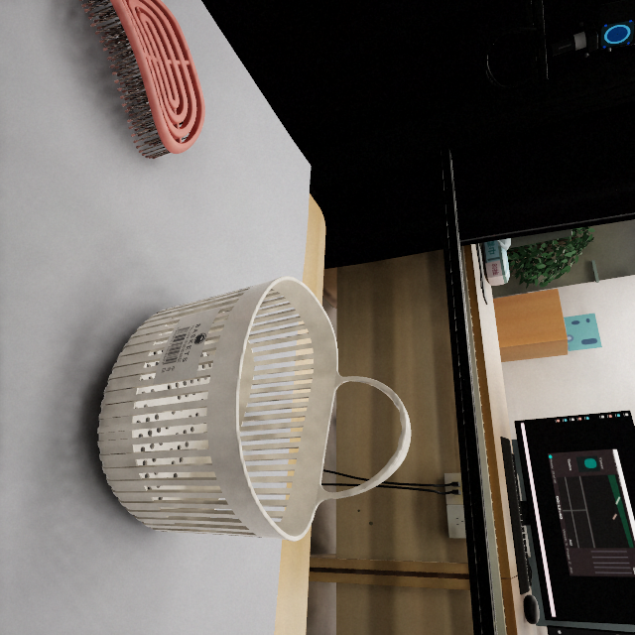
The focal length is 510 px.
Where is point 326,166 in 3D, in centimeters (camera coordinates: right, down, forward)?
(3.0, -47.6, 159.9)

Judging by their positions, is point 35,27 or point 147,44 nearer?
point 35,27

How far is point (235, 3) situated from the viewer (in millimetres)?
1417

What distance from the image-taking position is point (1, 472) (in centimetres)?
24.2

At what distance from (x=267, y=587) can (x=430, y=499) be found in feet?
3.89

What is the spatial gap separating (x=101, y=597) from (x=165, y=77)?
1.076 ft

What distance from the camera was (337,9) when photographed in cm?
144.1

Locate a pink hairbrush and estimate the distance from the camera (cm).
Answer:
(162, 77), 34.9 cm

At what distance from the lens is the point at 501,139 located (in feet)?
5.08

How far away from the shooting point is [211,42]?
49.1 centimetres

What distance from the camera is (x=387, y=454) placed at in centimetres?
161.5

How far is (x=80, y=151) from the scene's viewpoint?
0.32 meters

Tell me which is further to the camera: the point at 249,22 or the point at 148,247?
the point at 249,22

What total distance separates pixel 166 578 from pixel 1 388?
16.5cm

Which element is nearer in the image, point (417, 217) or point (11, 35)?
point (11, 35)

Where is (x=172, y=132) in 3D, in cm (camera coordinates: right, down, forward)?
(-10.2, -12.9, 35.5)

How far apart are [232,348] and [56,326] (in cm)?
10.3

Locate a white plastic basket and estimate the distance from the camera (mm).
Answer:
(193, 492), 265 mm

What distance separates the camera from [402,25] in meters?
1.48
